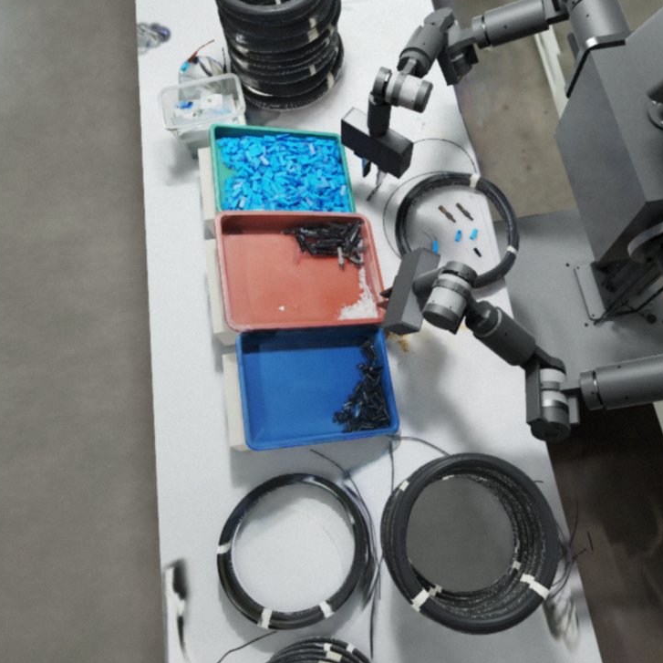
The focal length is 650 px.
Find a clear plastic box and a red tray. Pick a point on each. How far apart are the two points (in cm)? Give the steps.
Clear plastic box: pixel (195, 112), depth ≈ 149.7 cm
Red tray: pixel (272, 266), depth ≈ 139.8 cm
Gap across the image ≈ 40.3 cm
Depth gap = 149.7 - 139.8 = 9.9 cm
Straight-line distance = √(gap across the image² + depth gap²) = √(40.3² + 9.9²) = 41.5 cm
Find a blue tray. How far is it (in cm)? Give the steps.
Position in the image: (313, 382)
Edges: (240, 392), (391, 378)
Size in pixels = √((391 - 240)² + (392 - 378)²) = 152 px
Actual size ≈ 31.4 cm
Distance from the camera = focal length · actual size / size in pixels = 650 · 31.4 / 152 = 134.3 cm
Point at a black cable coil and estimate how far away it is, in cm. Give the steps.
Position in the image: (408, 500)
Edges: (391, 543), (559, 543)
Size in pixels = 559 - 391 = 168 px
Actual size ≈ 25.0 cm
Distance from the camera = focal length · actual size / size in pixels = 650 · 25.0 / 168 = 96.7 cm
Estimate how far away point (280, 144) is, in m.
1.516
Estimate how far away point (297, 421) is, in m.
1.280
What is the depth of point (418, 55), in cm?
125.2
